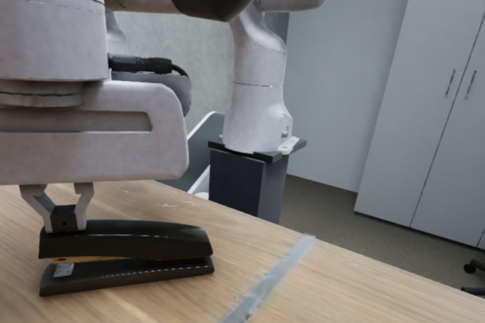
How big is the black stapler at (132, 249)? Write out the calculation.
True span ≈ 13.7 cm
Edge pixels: (53, 260), (209, 239)
Span in pixels = sqrt((209 - 53)^2 + (260 - 239)^2) = 157 px
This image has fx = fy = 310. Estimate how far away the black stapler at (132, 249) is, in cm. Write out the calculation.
Depth = focal length * true span / span in pixels = 310 * 13.7 / 157 = 27.1 cm
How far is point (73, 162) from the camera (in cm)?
23.0
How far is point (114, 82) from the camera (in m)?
0.221
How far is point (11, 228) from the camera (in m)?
0.366
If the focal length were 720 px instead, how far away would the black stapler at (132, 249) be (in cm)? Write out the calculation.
Depth = focal length * true span / span in pixels = 720 * 13.7 / 157 = 62.8 cm
